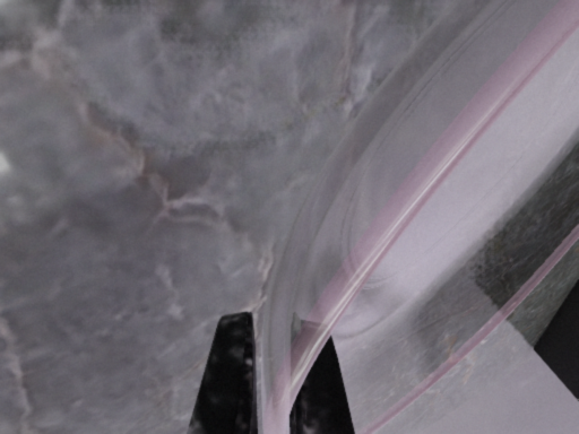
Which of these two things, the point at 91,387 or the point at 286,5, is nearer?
the point at 286,5

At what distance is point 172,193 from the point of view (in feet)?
0.462

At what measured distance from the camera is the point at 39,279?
0.138m

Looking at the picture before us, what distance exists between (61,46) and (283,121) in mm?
55

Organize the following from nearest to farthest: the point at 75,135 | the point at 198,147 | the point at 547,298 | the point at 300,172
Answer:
the point at 75,135 → the point at 198,147 → the point at 300,172 → the point at 547,298

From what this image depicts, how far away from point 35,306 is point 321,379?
0.273 feet

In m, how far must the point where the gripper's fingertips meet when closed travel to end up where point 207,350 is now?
0.110

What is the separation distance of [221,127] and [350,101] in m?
0.034

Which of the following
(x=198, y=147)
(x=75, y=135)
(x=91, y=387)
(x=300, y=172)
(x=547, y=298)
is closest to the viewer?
(x=75, y=135)

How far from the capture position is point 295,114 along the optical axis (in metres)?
0.144

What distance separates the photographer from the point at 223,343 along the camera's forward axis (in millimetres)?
91

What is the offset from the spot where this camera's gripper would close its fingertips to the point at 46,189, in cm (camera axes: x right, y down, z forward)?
(-4.3, -3.0, 1.4)

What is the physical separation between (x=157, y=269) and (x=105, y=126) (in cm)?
5.2

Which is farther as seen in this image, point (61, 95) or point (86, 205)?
point (86, 205)

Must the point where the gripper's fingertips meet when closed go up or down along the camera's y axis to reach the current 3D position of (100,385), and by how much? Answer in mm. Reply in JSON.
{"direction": "down", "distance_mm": 24}

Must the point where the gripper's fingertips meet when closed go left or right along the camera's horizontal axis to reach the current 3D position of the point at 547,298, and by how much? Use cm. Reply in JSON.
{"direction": "right", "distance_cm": 18.3}

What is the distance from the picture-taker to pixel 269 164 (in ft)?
0.500

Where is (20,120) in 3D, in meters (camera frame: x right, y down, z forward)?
(-0.043, -0.016, 0.105)

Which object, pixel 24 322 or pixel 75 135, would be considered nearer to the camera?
pixel 75 135

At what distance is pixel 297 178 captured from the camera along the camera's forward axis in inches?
6.44

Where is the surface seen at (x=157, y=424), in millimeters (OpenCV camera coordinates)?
(-47, 74, 234)

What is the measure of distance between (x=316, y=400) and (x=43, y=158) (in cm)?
6.5

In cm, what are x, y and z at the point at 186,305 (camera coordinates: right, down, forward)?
(-2.9, 2.5, 18.1)

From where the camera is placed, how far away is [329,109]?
0.149 metres

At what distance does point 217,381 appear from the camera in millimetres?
86

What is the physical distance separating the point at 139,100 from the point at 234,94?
0.020 metres

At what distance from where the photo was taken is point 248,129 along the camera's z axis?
0.139 metres
